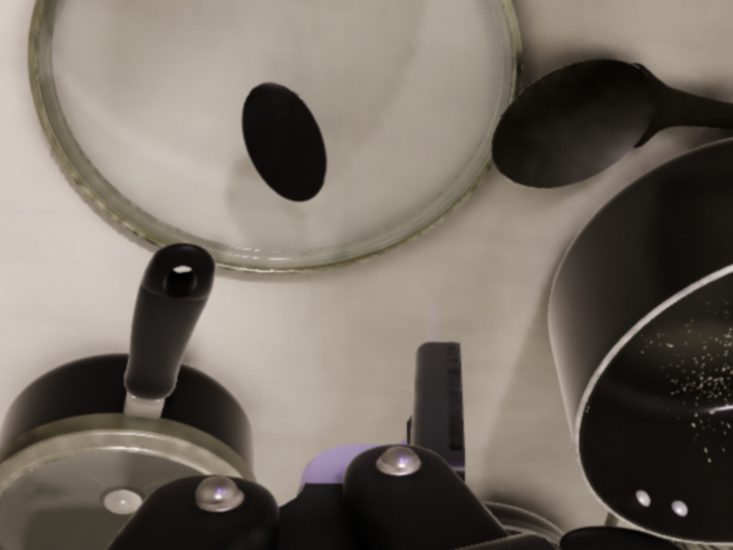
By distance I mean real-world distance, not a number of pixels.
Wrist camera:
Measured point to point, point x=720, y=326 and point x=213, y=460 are 0.306 m apart.
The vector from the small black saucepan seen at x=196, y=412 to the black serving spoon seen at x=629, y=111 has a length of 0.282 m.
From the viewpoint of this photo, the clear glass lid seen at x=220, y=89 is 0.504 m away.
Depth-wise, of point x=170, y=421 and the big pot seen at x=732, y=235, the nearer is the big pot seen at x=732, y=235.
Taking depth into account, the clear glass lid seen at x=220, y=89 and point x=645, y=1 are 0.203 m apart.
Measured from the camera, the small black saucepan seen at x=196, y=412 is 0.620 m away.
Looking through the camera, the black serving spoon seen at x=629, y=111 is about 0.559 m away.
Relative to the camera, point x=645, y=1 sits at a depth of 0.522 m.
